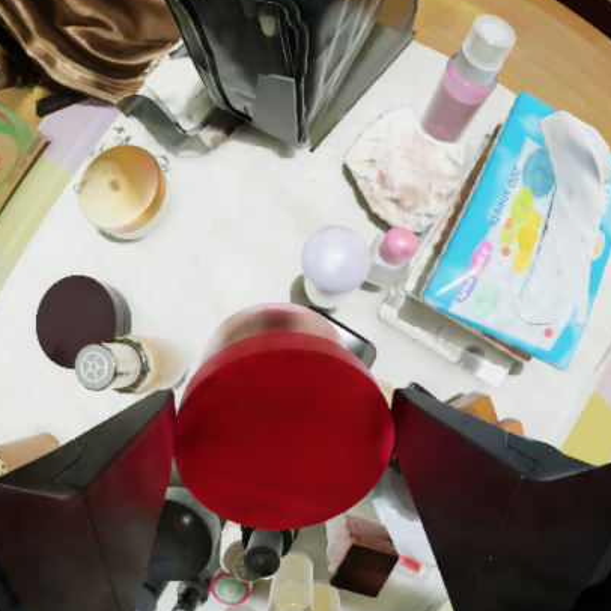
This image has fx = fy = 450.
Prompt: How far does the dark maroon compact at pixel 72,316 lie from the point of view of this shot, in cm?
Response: The distance from the camera to the dark maroon compact at pixel 72,316 is 30.7cm.

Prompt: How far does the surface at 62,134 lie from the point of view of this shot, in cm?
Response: The distance from the camera to the surface at 62,134 is 78.6cm.

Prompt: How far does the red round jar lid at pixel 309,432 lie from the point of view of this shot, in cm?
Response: The distance from the camera to the red round jar lid at pixel 309,432 is 10.2cm.

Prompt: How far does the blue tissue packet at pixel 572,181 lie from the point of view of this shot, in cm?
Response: The distance from the camera to the blue tissue packet at pixel 572,181 is 24.3cm.

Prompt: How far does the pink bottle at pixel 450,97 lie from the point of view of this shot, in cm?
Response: The distance from the camera to the pink bottle at pixel 450,97 is 26.5cm.

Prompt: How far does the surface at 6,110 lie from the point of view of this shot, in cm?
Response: The distance from the camera to the surface at 6,110 is 62.1cm.

